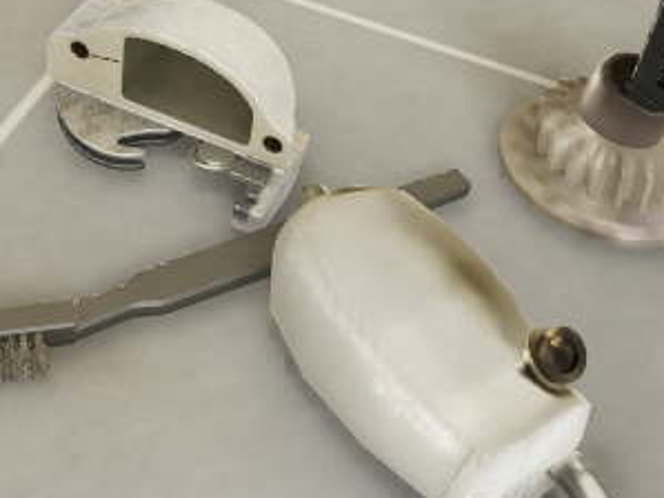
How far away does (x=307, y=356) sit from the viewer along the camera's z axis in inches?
11.41

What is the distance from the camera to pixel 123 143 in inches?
13.98

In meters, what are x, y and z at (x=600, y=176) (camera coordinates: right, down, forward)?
(0.094, -0.025, 0.370)

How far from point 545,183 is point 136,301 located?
15.7 cm

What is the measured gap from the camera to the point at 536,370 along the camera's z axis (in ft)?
0.904

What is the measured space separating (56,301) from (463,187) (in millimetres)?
148

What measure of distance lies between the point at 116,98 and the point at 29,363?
10.1 cm

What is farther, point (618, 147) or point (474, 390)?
point (618, 147)

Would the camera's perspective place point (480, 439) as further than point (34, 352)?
No

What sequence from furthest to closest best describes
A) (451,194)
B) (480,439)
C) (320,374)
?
(451,194)
(320,374)
(480,439)

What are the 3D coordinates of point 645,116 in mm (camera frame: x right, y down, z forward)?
(106, -45, 358)

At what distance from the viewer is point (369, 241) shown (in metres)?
0.290

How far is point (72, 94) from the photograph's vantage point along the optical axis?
35.8cm

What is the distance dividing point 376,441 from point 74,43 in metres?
0.167

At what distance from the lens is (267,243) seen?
33.6cm

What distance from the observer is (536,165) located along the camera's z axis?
386mm

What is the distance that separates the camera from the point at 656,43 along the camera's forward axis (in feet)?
1.024

